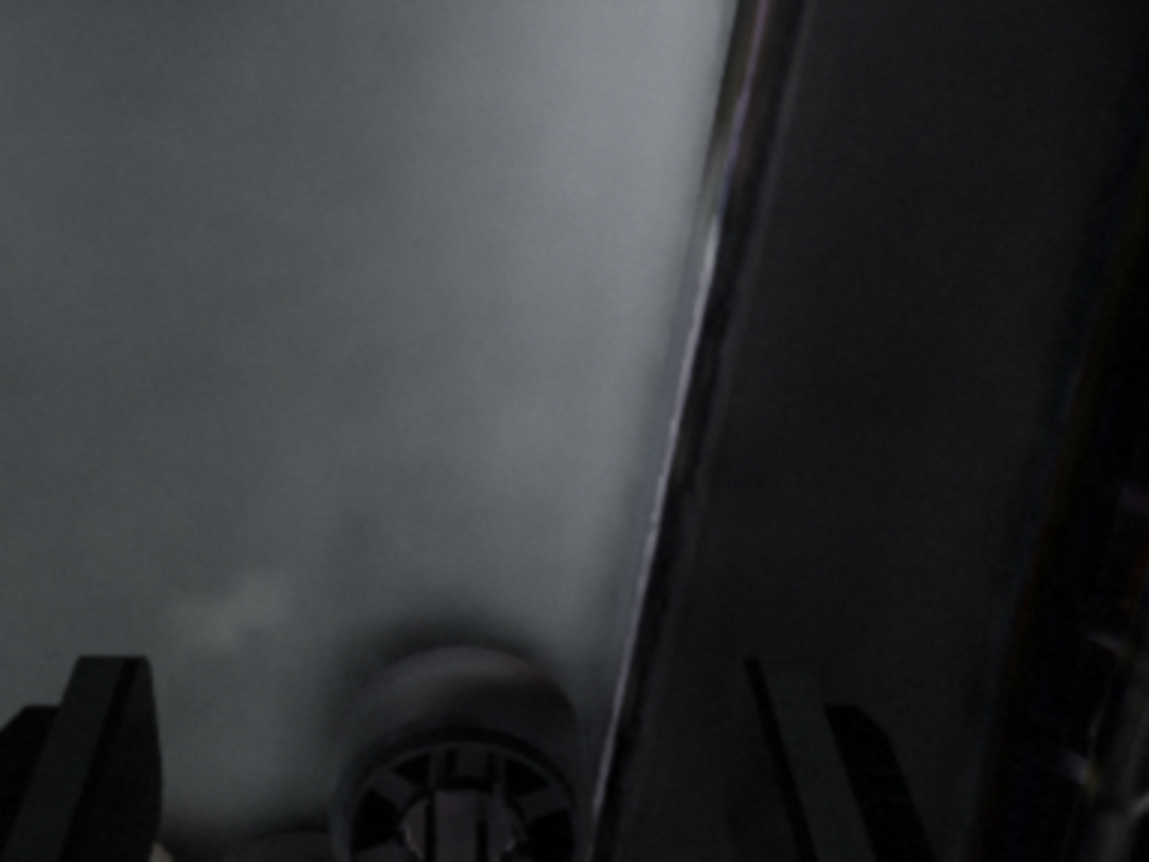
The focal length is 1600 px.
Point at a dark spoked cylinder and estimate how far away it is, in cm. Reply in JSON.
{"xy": [369, 794], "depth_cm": 22.8}
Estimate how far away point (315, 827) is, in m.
0.241
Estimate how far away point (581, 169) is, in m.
0.201
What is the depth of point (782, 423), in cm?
19.9
